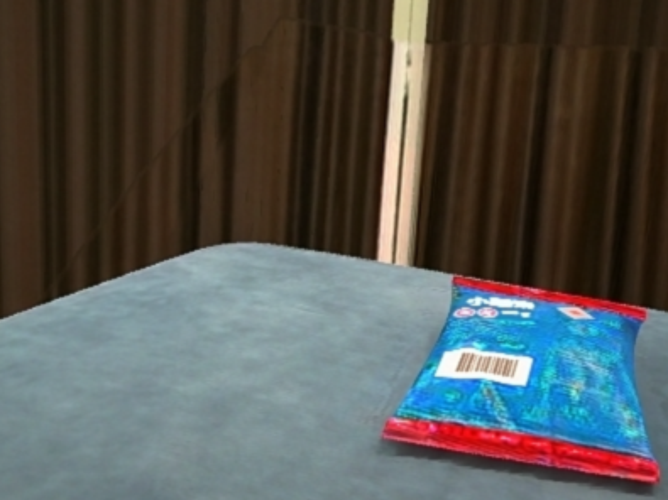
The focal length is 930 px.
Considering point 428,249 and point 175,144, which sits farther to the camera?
point 428,249

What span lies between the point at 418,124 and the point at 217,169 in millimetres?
277

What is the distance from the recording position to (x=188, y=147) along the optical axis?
1.13 m

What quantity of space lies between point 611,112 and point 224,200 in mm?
472

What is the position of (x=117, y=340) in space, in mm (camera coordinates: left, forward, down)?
(125, 549, 52)

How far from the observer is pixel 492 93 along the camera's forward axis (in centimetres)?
112.1

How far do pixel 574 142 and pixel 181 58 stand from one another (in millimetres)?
469

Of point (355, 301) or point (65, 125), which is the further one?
point (65, 125)

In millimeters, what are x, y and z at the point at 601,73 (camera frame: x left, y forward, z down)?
(-295, 1005, -195)

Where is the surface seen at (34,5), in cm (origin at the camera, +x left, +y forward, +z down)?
(35.2, 110.6, -28.8)

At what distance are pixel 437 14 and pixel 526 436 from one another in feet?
2.80

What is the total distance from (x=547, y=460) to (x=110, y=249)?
0.85m

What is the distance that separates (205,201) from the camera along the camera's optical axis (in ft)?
3.75

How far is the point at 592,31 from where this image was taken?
3.319 feet

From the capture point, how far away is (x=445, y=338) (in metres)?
0.50

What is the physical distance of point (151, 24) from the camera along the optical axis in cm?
109.7

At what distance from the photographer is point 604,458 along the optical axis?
16.13 inches

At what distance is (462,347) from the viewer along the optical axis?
47.8cm

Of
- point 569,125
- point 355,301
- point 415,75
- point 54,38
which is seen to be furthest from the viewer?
point 415,75

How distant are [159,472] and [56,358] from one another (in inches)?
5.67

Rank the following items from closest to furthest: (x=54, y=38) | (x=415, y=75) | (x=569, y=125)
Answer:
1. (x=569, y=125)
2. (x=54, y=38)
3. (x=415, y=75)

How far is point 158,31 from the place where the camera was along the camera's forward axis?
3.602 ft

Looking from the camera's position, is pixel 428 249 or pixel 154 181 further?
pixel 428 249
